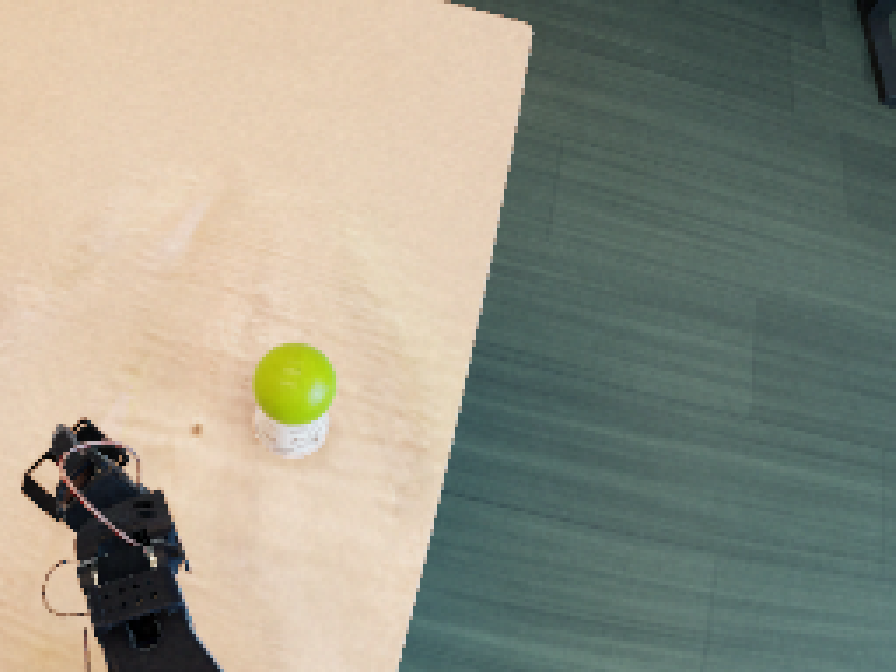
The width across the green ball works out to 59 mm.
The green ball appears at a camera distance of 629 mm.
